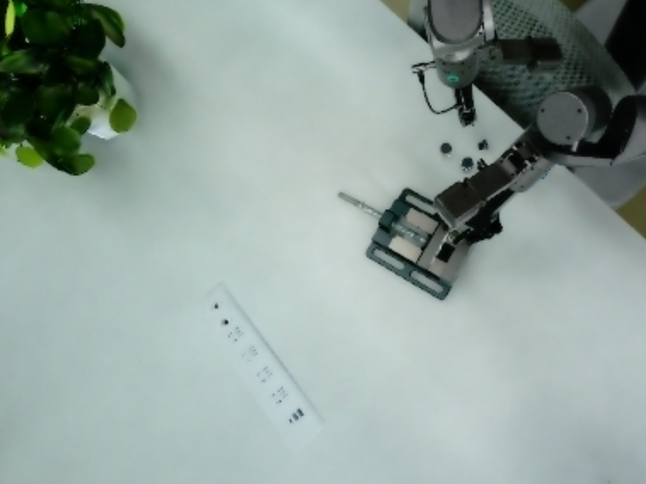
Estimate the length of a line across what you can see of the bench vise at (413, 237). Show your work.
Actual size ≈ 25.0 cm
Opposite edges: (337, 192), (463, 267)
Apparent size = √((463 − 337)² + (267 − 192)²) = 147 px
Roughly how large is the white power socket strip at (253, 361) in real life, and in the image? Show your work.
Actual size ≈ 30.1 cm
Opposite edges: (204, 294), (311, 439)
Apparent size = √((311 − 204)² + (439 − 294)²) = 180 px
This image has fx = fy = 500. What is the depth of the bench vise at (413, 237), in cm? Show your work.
Distance = focal length × actual size ÷ apparent size = 500 × 25.0 ÷ 147 = 85.0 cm
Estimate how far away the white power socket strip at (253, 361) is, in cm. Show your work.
Distance = focal length × actual size ÷ apparent size = 500 × 30.1 ÷ 180 = 83.6 cm
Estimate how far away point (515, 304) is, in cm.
79.1
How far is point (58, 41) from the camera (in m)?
0.787
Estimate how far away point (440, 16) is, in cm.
52.7
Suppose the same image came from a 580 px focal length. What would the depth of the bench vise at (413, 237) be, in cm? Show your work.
Distance = focal length × actual size ÷ apparent size = 580 × 25.0 ÷ 147 = 98.6 cm
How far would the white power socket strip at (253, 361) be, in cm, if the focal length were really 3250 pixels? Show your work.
Distance = focal length × actual size ÷ apparent size = 3250 × 30.1 ÷ 180 = 543.5 cm
